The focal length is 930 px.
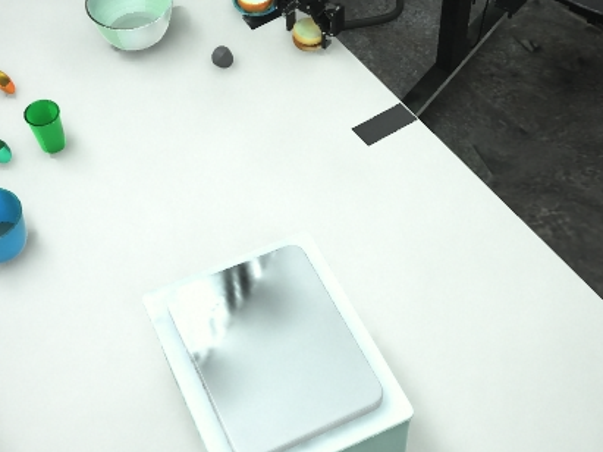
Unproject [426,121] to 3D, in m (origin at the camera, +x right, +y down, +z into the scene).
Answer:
(0.359, -0.302, 2.680)

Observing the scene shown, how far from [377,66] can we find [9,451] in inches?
71.90

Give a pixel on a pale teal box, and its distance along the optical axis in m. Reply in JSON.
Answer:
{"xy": [256, 358], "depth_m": 1.127}

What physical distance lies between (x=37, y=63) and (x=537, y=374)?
1058mm

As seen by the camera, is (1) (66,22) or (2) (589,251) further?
(2) (589,251)

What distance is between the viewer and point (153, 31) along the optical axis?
170.0 centimetres

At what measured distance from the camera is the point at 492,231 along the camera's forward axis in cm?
149.1

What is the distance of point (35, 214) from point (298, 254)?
54.1 cm

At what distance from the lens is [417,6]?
2962 millimetres

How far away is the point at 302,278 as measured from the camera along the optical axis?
1.194 meters

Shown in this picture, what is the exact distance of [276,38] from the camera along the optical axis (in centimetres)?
176.0

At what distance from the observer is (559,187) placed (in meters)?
2.529

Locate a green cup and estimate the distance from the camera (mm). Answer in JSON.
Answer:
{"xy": [50, 137], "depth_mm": 1571}

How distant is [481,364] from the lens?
1354 millimetres

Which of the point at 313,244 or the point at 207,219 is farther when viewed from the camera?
the point at 207,219

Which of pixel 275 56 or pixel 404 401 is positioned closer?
pixel 404 401

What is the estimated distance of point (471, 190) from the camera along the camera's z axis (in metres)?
1.540

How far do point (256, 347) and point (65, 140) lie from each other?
2.175ft

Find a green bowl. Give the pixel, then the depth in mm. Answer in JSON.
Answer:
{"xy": [118, 3], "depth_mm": 1789}

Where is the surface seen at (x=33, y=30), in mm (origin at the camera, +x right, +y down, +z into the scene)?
(-517, -377, 1792)
